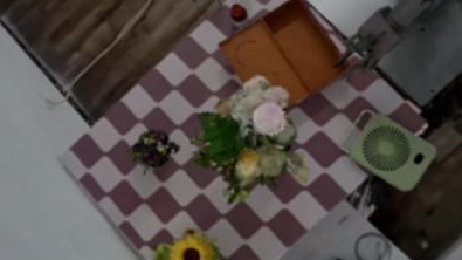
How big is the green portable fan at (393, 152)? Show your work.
True size ≈ 20.1 cm
Edges: (352, 126), (423, 172)
Size in pixels = √((423 - 352)² + (172 - 126)²) = 85 px
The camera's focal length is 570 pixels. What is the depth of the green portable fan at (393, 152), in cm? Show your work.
Distance from the camera = focal length · true size / size in pixels = 570 · 20.1 / 85 = 134.8 cm
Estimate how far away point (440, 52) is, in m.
1.884
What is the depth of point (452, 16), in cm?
189.4
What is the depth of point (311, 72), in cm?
154.5
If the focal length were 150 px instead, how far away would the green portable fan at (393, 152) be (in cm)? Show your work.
Distance from the camera = focal length · true size / size in pixels = 150 · 20.1 / 85 = 35.5 cm
